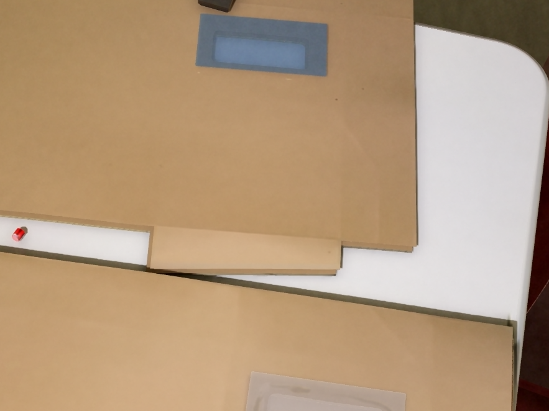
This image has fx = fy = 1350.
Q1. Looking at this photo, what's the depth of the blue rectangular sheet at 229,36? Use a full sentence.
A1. Judging by eye, the blue rectangular sheet at 229,36 is 99.2cm from the camera.

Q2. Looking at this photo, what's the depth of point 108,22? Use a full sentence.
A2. Judging by eye, point 108,22 is 99.3cm from the camera.

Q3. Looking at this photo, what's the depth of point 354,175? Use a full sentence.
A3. Judging by eye, point 354,175 is 92.8cm from the camera.

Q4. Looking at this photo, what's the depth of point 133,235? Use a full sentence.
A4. Judging by eye, point 133,235 is 89.0cm from the camera.

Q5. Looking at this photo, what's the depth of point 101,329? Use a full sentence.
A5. Judging by eye, point 101,329 is 83.0cm from the camera.

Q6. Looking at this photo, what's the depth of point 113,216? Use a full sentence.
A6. Judging by eye, point 113,216 is 89.1cm from the camera.

